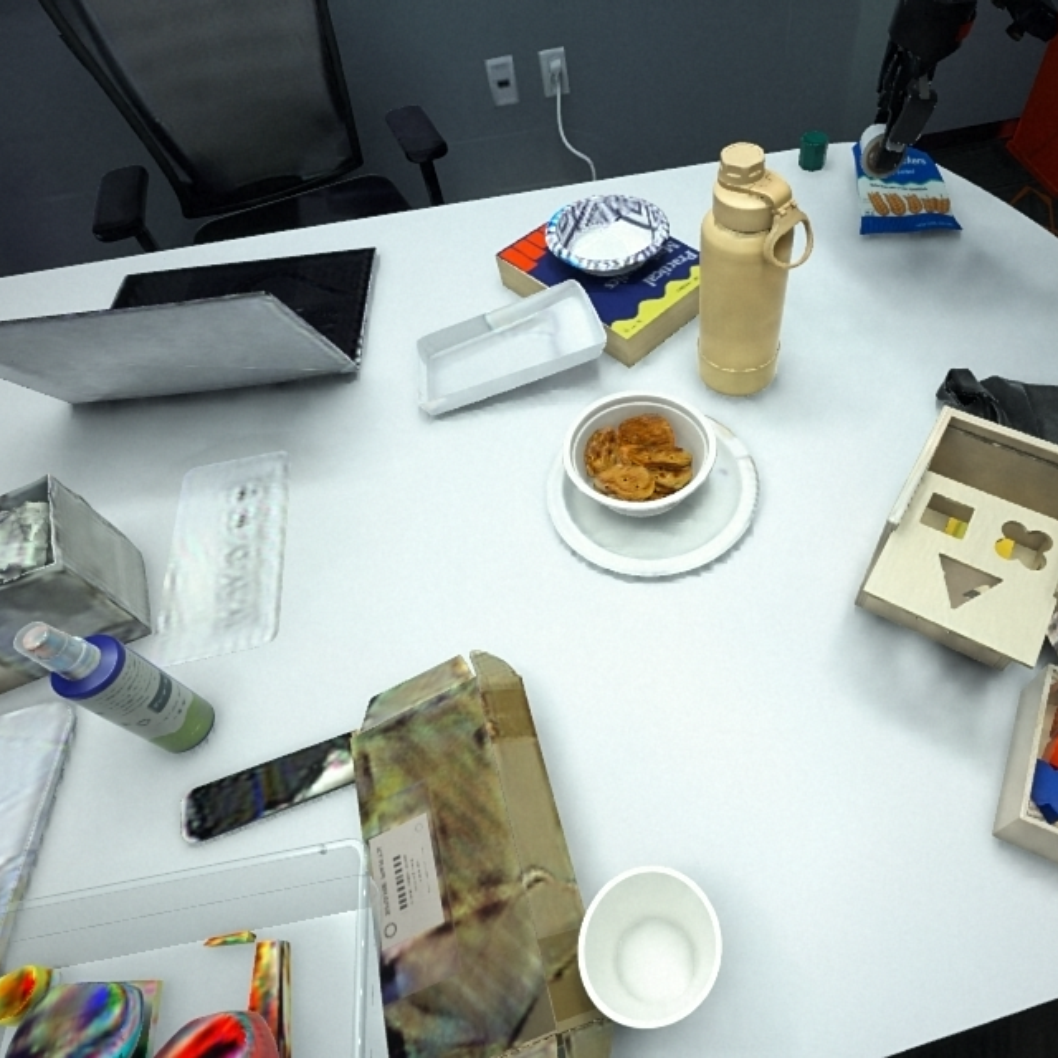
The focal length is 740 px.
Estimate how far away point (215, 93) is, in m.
1.50
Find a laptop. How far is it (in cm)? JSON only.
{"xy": [187, 306], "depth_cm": 68.4}
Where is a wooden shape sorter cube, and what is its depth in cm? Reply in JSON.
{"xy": [898, 576], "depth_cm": 56.5}
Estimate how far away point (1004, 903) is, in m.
0.55
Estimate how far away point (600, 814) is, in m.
0.60
